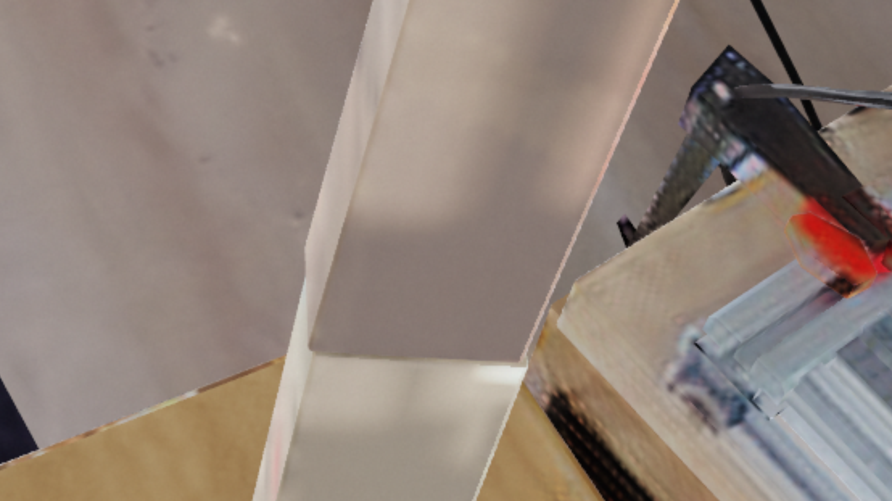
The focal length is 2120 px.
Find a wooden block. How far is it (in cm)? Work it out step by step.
Position in the image: (495, 215)
Edges: (359, 51), (624, 125)
Size in pixels = sqrt((624 - 359)^2 + (125 - 51)^2) = 275 px
Actual size ≈ 2.8 cm
Distance = focal length * actual size / size in pixels = 2120 * 2.8 / 275 = 21.6 cm
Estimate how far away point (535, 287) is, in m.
0.233
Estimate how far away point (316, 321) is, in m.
0.234
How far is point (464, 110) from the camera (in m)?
0.208
